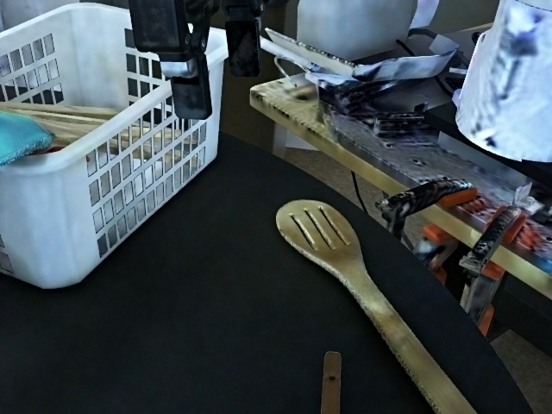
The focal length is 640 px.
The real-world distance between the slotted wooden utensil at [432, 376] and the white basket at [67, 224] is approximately 26.1 cm.
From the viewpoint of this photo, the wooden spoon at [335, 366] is 37.8 cm away.
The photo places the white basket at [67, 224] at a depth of 43.6 cm.
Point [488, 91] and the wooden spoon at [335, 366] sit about 36.5 cm from each other.
